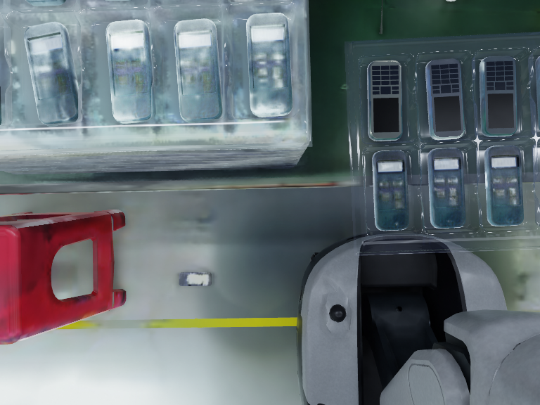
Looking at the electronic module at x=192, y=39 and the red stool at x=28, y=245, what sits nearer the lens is the electronic module.
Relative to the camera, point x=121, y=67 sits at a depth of 46.0cm.
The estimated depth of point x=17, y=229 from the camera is 94.2cm.
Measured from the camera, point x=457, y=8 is 60.0cm away.
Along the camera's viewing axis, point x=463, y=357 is 55.5cm out.
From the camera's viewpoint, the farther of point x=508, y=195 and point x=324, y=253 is point x=324, y=253.
